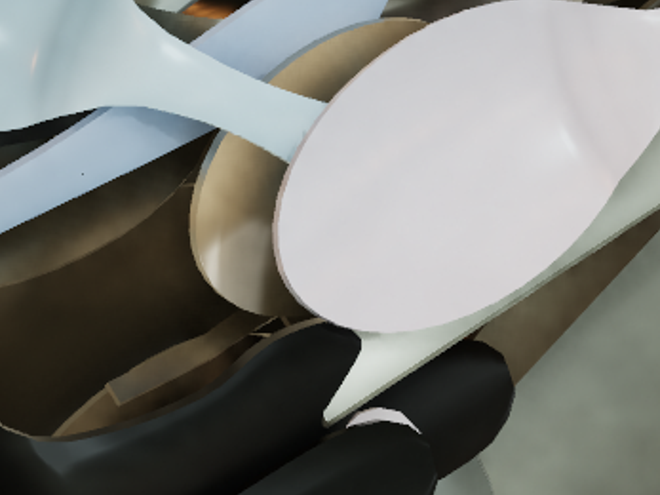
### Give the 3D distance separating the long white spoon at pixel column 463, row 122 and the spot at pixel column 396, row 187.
1.4 cm

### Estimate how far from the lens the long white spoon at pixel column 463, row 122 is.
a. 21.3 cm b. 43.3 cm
a. 21.3 cm

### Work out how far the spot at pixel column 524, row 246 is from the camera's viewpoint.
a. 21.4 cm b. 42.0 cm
a. 21.4 cm

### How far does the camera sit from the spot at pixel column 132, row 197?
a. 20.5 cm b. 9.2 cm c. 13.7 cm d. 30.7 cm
a. 20.5 cm

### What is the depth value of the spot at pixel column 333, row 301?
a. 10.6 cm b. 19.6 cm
b. 19.6 cm

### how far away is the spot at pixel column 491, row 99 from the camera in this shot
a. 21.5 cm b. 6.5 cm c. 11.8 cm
a. 21.5 cm

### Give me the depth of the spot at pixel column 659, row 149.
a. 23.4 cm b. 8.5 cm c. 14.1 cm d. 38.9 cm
a. 23.4 cm

